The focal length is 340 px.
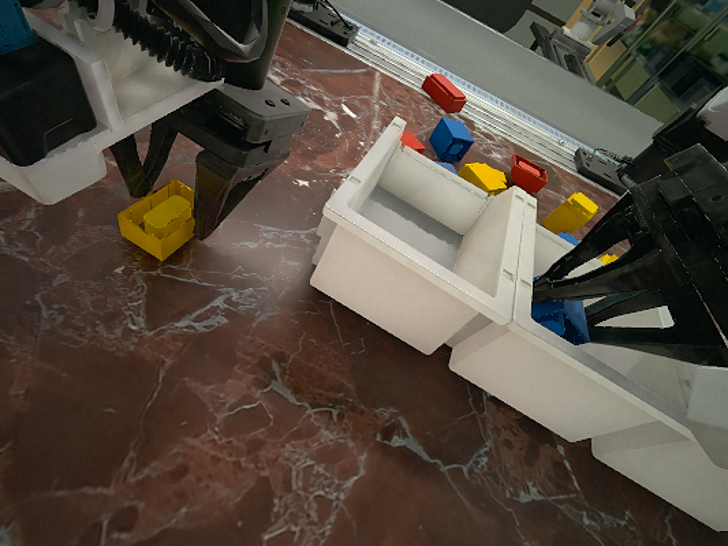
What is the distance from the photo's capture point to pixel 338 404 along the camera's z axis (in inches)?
8.28

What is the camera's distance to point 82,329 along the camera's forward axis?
0.18 m

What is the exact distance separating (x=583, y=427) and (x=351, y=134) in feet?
1.11

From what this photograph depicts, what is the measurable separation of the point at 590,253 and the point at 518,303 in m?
0.06

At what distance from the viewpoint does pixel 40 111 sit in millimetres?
95

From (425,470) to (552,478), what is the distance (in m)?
0.10

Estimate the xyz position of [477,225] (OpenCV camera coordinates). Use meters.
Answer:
(0.102, -0.044, 0.326)

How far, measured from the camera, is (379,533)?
18.1 centimetres

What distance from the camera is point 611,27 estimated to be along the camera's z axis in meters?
0.91

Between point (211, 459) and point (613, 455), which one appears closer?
point (211, 459)

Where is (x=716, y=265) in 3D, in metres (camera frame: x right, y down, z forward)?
(0.150, -0.003, 0.161)

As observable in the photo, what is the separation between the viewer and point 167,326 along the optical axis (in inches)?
7.68

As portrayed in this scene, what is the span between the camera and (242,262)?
0.787 ft

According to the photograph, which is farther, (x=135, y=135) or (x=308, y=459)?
(x=135, y=135)

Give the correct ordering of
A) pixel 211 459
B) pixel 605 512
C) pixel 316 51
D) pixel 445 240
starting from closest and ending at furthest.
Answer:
1. pixel 211 459
2. pixel 605 512
3. pixel 445 240
4. pixel 316 51

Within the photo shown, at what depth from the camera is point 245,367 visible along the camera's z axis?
200mm

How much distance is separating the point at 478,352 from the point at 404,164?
0.19 metres
